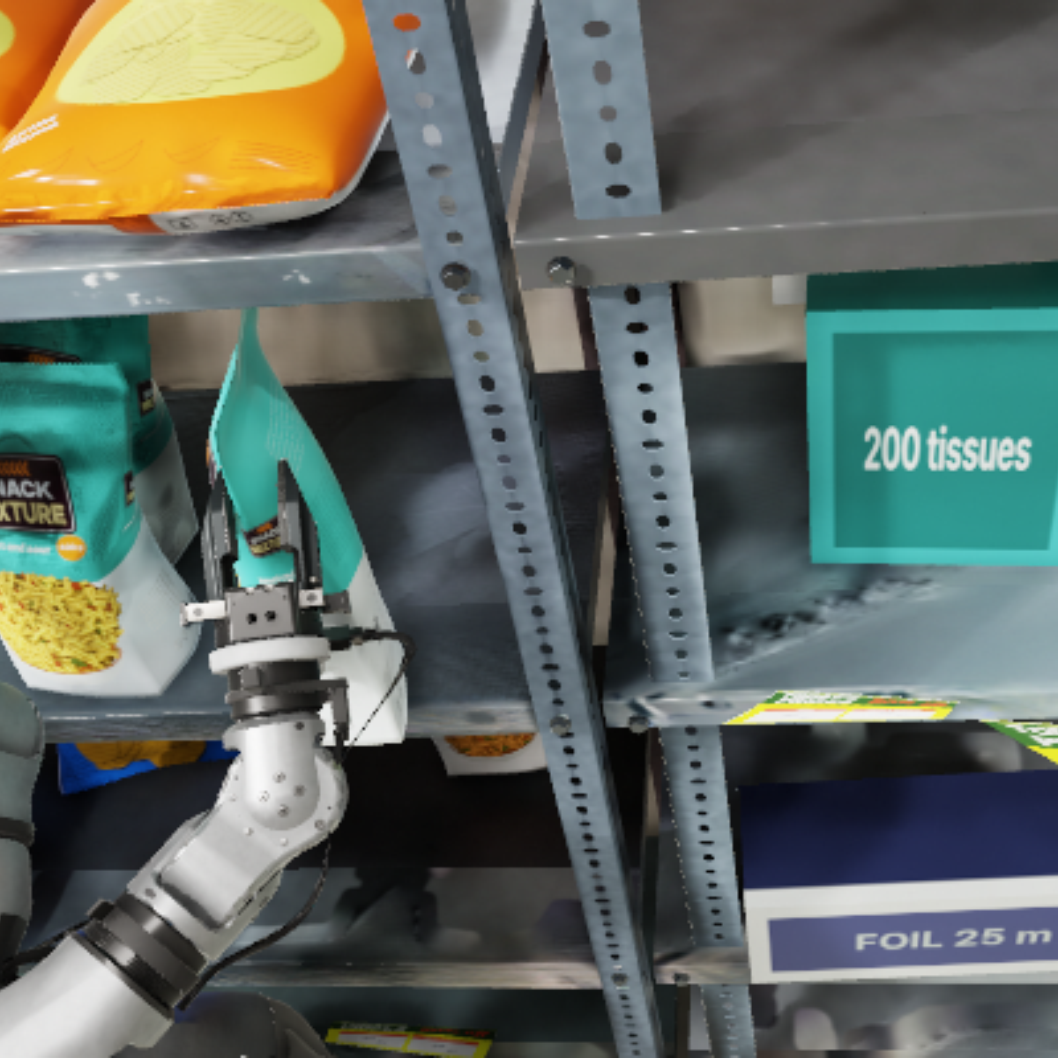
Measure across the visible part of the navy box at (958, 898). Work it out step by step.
Real size ≈ 17.4 cm
Edge pixels: (953, 775), (962, 975)
Apparent size = √((962 − 953)² + (975 − 775)²) = 200 px
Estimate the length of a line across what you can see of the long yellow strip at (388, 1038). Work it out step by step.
Real size ≈ 19.6 cm
Edge pixels: (328, 1035), (491, 1044)
Apparent size = √((491 − 328)² + (1044 − 1035)²) = 163 px
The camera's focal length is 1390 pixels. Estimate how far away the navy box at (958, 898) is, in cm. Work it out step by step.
Depth = focal length × real size / apparent size = 1390 × 17.4 / 200 = 120.9 cm
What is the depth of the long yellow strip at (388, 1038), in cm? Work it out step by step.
Depth = focal length × real size / apparent size = 1390 × 19.6 / 163 = 167.1 cm
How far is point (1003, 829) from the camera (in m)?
1.163
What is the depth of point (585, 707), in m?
0.985
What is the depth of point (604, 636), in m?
1.566
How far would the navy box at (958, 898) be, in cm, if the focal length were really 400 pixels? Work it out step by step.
Depth = focal length × real size / apparent size = 400 × 17.4 / 200 = 34.8 cm
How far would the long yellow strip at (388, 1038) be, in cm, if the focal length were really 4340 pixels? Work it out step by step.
Depth = focal length × real size / apparent size = 4340 × 19.6 / 163 = 521.9 cm
